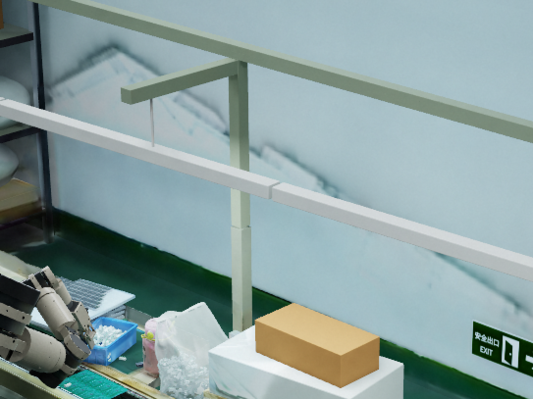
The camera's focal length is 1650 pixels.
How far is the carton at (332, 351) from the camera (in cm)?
457.2
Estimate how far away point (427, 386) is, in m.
6.314
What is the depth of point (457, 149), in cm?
585.8
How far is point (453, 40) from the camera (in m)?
5.724
